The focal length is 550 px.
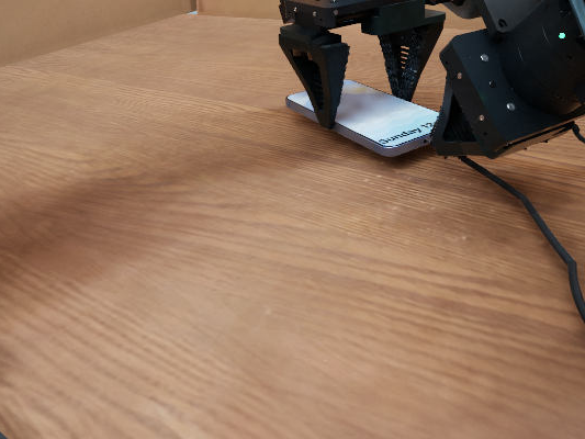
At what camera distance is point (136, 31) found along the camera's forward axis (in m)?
0.985

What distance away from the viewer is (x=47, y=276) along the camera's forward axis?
340 millimetres

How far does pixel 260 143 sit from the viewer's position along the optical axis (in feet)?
1.595

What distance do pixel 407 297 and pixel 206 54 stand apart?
23.58 inches

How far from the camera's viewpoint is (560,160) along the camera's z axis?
40.0 centimetres

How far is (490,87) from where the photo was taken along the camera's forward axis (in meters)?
0.292

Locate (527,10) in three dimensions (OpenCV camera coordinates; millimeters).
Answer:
(132, -117, 308)

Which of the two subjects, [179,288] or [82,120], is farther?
[82,120]

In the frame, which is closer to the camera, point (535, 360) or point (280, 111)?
point (535, 360)

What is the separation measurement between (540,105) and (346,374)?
0.579 feet

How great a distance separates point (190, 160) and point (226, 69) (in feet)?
0.906

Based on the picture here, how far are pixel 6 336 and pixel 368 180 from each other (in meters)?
0.251

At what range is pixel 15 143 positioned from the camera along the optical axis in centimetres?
54.9

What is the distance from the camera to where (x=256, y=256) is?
33.5 centimetres

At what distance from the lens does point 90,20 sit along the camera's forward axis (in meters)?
0.940

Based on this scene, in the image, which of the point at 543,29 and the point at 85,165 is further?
the point at 85,165

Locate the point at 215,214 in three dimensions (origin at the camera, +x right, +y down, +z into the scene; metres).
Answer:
(-0.053, -0.003, 0.384)

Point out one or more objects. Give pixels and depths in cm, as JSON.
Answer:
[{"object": "black charging cable", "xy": [574, 279], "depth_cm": 26.8}]
